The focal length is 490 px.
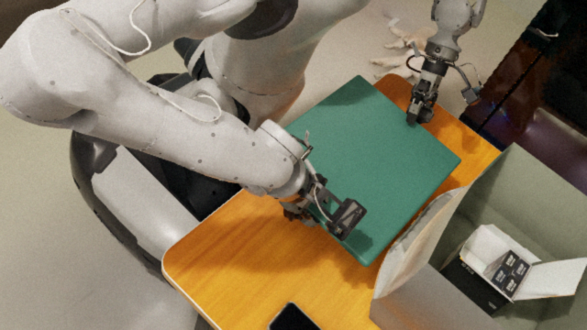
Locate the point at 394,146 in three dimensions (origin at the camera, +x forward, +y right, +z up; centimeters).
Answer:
(110.6, 22.9, 4.2)

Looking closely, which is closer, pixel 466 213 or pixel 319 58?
pixel 466 213

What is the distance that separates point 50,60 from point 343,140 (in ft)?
2.272

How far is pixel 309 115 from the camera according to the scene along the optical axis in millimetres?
1090

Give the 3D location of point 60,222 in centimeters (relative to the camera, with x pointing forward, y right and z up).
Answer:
(176.3, -83.7, -20.6)

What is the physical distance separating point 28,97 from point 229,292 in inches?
23.20

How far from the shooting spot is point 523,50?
1227mm

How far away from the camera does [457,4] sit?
1.043 m

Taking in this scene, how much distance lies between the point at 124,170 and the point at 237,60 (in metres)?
0.692

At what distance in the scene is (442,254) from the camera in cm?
114.6

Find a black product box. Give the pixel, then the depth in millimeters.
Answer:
(509,283), 1021 millimeters

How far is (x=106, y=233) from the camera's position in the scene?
70.11 inches

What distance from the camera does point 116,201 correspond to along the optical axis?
1.484 m

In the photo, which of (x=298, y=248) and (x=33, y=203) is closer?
(x=298, y=248)

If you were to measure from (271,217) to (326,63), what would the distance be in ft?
5.473

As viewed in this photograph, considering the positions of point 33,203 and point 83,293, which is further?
point 33,203

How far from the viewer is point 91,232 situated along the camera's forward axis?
5.802 ft

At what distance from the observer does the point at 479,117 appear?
1.408 m

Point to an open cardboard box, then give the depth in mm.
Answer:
(488, 237), 1099 mm
